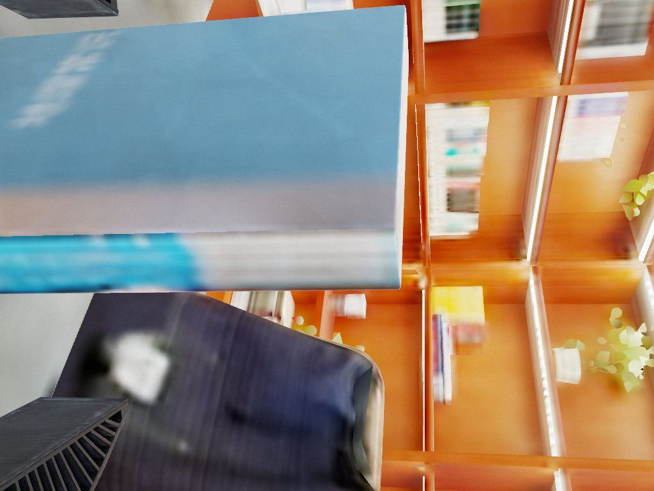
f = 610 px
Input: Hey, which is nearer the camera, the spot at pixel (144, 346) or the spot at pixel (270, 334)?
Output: the spot at pixel (144, 346)
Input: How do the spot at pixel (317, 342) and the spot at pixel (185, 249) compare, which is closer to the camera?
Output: the spot at pixel (185, 249)
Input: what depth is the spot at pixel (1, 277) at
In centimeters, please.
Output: about 20.6 cm
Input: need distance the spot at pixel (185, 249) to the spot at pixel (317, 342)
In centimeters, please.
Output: about 77.9 cm
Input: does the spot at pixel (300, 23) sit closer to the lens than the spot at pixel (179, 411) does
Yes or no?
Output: yes
